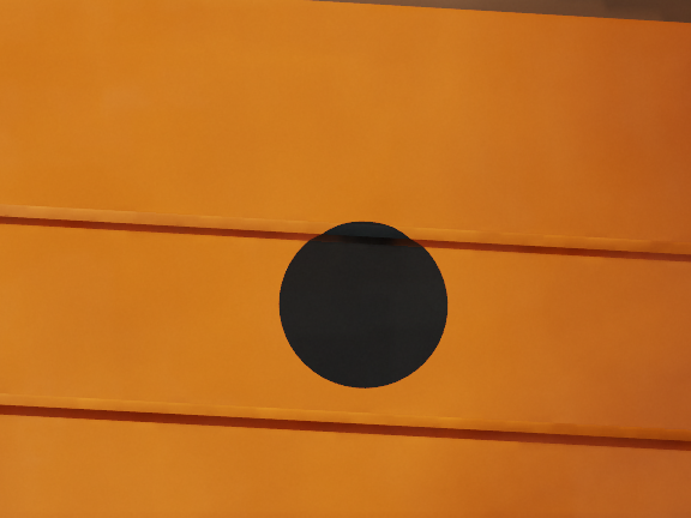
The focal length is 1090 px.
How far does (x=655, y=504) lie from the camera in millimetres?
31

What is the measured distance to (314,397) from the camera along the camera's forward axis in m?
0.032

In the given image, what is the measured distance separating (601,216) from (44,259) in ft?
0.055

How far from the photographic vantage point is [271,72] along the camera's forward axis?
0.110 ft

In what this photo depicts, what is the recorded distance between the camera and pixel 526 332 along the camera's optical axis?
0.106 feet

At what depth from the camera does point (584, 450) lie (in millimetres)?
32

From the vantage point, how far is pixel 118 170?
33mm

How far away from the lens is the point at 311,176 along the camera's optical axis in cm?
3.3

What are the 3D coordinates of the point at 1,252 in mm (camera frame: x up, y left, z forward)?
(0, 10, 32)

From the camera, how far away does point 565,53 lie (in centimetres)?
3.4

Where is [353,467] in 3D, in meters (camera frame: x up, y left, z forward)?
(-0.006, 0.000, 0.031)

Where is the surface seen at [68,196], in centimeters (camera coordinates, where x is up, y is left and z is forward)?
(0.2, 0.8, 3.3)

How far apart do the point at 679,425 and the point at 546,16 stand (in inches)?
0.52

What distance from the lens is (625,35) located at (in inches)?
1.35
